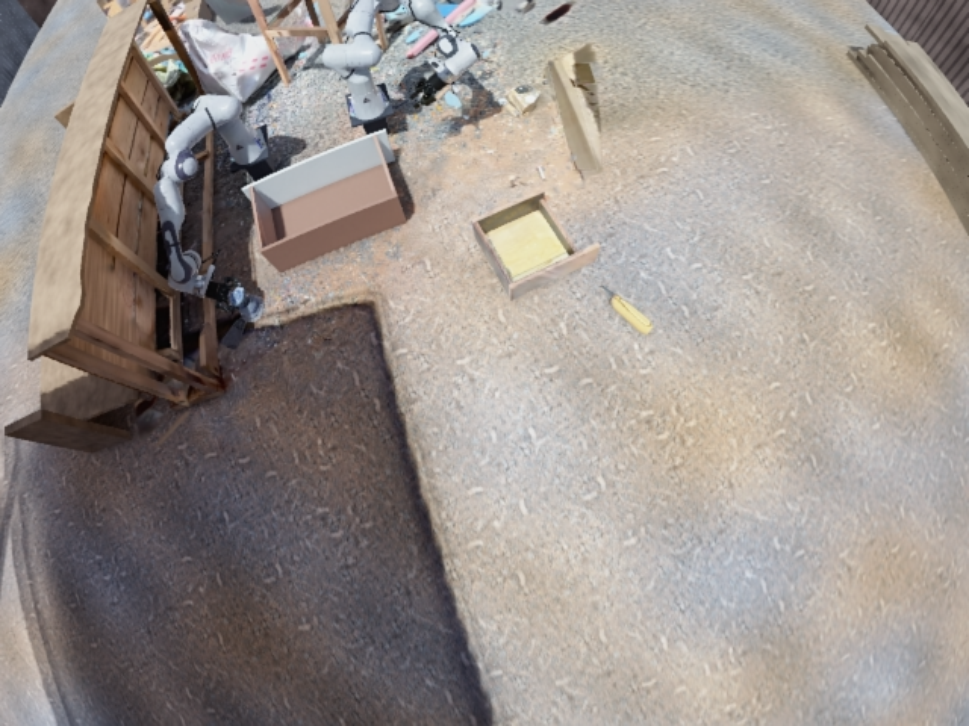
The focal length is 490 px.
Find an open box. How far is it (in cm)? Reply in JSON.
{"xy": [320, 201], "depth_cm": 207.2}
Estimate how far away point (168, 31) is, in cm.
172.1
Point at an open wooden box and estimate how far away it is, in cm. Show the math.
Pixel: (526, 226)
Edges: (517, 199), (555, 279)
Size in the image = √((555 − 517)² + (279 − 199)²) = 89 px
True size ≈ 35.7 cm
Depth = focal length × true size / size in the image = 490 × 35.7 / 89 = 196.6 cm
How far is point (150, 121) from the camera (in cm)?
184.2
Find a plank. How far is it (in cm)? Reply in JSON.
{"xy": [567, 94], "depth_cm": 217.2}
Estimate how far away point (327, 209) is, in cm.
205.9
